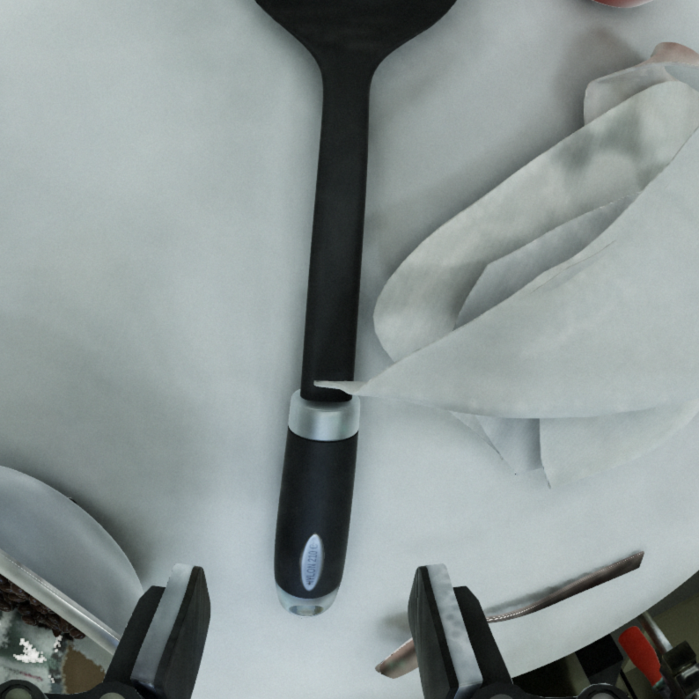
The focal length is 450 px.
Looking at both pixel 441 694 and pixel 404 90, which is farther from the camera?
pixel 404 90

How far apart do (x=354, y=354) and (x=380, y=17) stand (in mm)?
103

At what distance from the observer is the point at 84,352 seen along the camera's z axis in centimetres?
14.7

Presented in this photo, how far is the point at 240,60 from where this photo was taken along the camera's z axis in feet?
0.387

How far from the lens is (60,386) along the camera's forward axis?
151 mm

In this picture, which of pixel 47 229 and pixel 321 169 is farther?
pixel 47 229

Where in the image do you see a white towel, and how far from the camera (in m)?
(511, 320), 0.098 m

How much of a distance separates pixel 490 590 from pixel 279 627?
113mm

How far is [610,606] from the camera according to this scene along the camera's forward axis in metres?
0.240

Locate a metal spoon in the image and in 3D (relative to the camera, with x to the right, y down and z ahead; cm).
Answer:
(575, 588), at (13.3, 14.1, 21.7)

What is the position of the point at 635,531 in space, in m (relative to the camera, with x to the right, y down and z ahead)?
(0.166, 0.107, 0.212)

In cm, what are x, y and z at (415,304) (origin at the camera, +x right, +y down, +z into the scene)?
(2.0, -1.3, 13.3)

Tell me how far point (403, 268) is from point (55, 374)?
13.5cm

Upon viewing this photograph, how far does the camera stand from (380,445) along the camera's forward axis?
170 millimetres

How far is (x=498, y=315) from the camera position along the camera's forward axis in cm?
9.8

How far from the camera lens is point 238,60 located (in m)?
0.118

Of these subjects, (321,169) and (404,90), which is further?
(404,90)

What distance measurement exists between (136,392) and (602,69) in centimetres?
21.4

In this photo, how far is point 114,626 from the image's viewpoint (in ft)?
0.377
